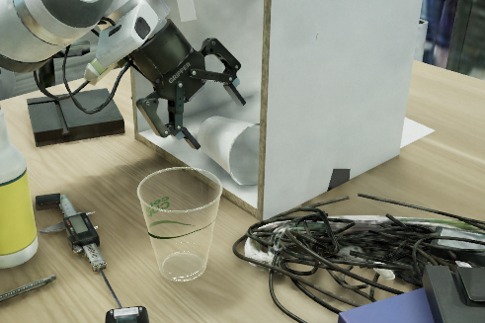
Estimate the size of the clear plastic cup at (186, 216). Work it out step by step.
Actual size: about 12.6 cm
Opposite edges: (173, 168), (202, 272)
Size in the image = sqrt((202 - 173)^2 + (272 - 168)^2) = 108 px
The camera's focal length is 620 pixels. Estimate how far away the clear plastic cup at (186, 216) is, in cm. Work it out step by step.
Depth = focal length * actual size / size in the image = 620 * 12.6 / 108 = 72.3 cm
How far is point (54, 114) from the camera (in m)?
1.058
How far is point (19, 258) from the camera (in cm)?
73.2
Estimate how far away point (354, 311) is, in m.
0.555
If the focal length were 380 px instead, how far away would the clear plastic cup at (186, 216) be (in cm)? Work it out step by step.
Depth = focal length * actual size / size in the image = 380 * 12.6 / 108 = 44.3 cm
